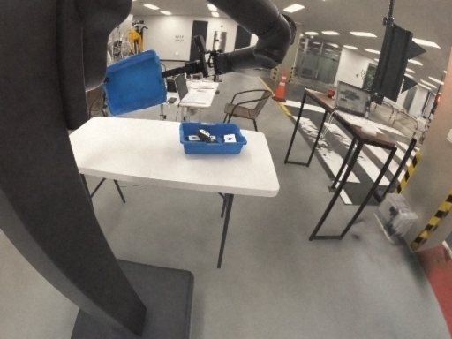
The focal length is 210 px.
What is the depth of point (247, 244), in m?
1.49
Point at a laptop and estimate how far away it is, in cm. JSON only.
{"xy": [357, 97], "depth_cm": 128.4}
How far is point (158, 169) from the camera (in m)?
0.85
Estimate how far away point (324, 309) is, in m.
1.06
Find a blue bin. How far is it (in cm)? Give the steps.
Pixel: (232, 148)
Edge pixels: (180, 138), (245, 138)
Apparent span = 245 − 180 = 65 px
True span ≈ 31.5 cm
Depth = focal length × true span ÷ apparent span = 210 × 31.5 ÷ 65 = 101.8 cm
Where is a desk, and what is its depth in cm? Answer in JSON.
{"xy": [365, 138], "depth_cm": 102.7}
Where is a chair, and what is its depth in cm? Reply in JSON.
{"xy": [236, 111], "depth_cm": 259.6}
